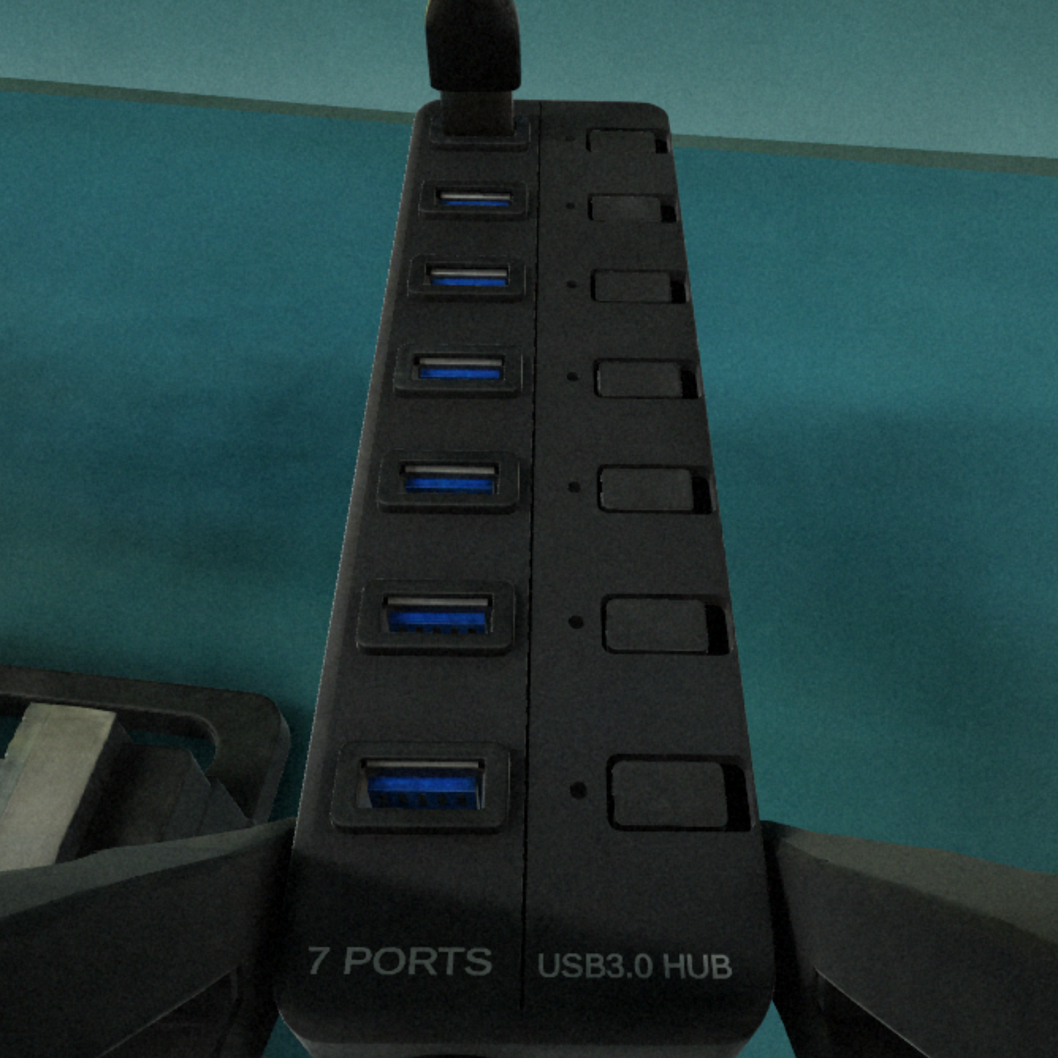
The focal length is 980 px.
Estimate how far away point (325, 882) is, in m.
0.093
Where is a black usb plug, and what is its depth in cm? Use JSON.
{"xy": [477, 95], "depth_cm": 16.4}
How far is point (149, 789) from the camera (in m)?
0.175
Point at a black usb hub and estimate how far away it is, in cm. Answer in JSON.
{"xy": [548, 889], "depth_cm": 9.3}
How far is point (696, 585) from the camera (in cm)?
11.4
